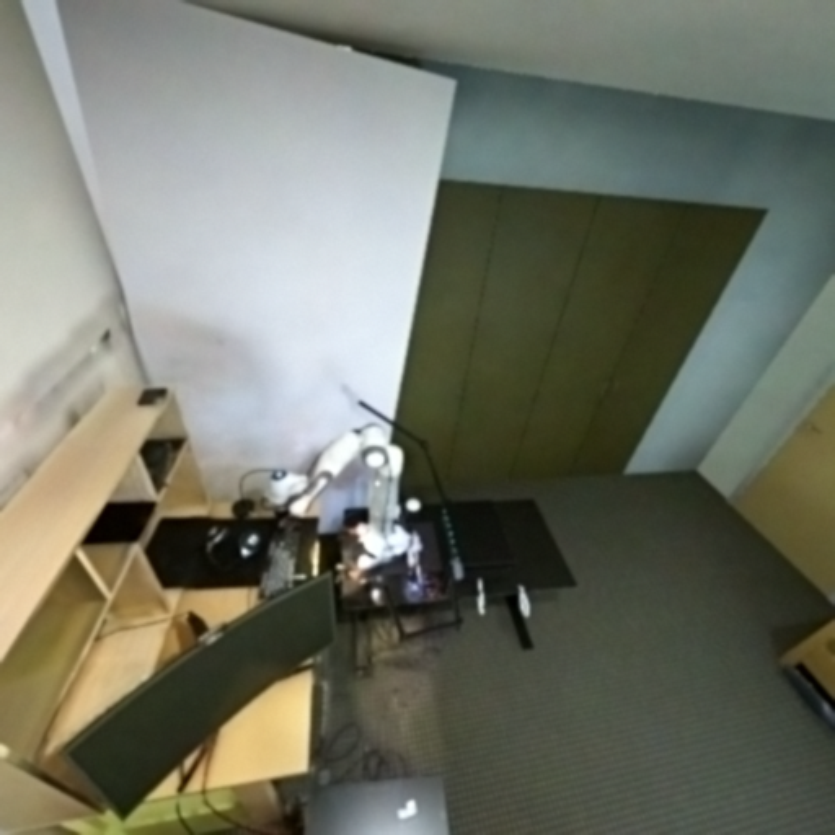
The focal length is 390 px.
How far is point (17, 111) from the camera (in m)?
1.25
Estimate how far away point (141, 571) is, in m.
1.45
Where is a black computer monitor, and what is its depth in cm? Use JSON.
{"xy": [128, 755], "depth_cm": 101.7}
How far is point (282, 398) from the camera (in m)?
2.23
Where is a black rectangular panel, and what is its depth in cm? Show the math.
Pixel: (478, 517)
Endpoints: (451, 542), (503, 528)
Apparent size = √((503 - 451)² + (542 - 528)²) = 54 px
Actual size ≈ 29.5 cm
Distance = focal length × actual size / apparent size = 390 × 29.5 / 54 = 213.1 cm
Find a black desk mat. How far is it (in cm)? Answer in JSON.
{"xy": [167, 535], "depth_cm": 192.6}
